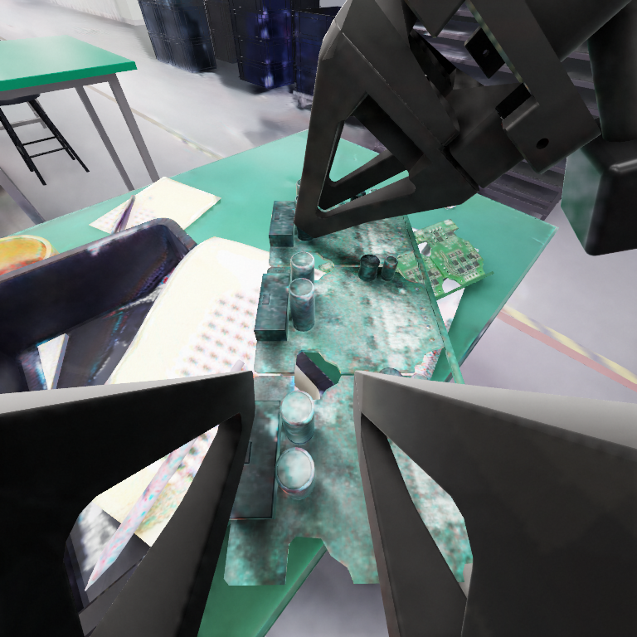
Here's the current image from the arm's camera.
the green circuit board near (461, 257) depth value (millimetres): 312
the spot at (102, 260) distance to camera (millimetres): 249
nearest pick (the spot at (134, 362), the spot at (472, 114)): spot at (472, 114)
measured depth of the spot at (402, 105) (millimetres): 82
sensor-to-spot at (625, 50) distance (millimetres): 84
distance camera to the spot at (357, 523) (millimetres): 82
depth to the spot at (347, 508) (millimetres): 84
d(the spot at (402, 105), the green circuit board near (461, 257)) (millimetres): 266
